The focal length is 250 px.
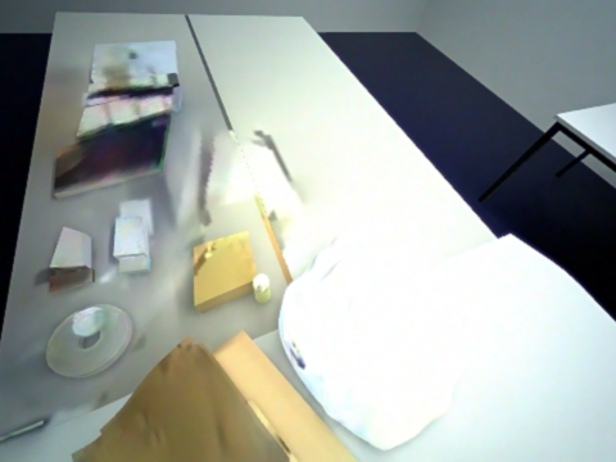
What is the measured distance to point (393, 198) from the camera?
990mm

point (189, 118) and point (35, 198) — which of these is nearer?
point (35, 198)

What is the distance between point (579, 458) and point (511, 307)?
33.7 cm

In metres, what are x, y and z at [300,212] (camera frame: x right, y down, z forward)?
(-0.019, -0.066, 0.906)

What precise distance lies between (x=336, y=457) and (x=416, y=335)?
0.959 ft

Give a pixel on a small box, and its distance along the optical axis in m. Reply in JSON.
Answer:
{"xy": [77, 253], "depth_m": 0.722}

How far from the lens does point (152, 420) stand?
0.46m

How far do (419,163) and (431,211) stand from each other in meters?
0.27

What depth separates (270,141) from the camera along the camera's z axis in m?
1.09

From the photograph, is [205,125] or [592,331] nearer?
[592,331]

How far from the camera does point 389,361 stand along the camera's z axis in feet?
1.78

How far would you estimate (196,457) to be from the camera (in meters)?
0.42

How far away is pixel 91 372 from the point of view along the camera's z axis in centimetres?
58.5

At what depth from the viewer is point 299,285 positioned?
0.65 metres

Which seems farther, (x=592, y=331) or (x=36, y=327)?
(x=592, y=331)

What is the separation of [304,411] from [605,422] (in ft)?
2.40

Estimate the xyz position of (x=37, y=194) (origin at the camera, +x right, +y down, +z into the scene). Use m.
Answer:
(-0.831, -0.113, 0.842)

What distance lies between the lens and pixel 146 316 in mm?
676
